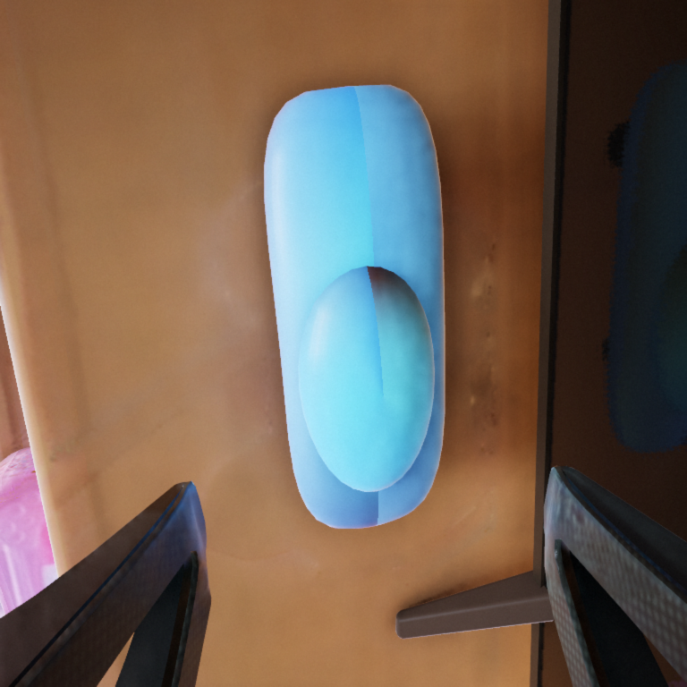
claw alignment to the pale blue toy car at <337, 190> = 0.2 inches to the left and 1.7 inches up
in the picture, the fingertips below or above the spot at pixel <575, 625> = above
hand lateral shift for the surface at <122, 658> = 3.4 inches to the left
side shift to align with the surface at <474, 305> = 1.6 inches to the right
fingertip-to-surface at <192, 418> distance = 3.6 inches
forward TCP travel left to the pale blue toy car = 2.3 inches
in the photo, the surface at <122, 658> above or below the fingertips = below
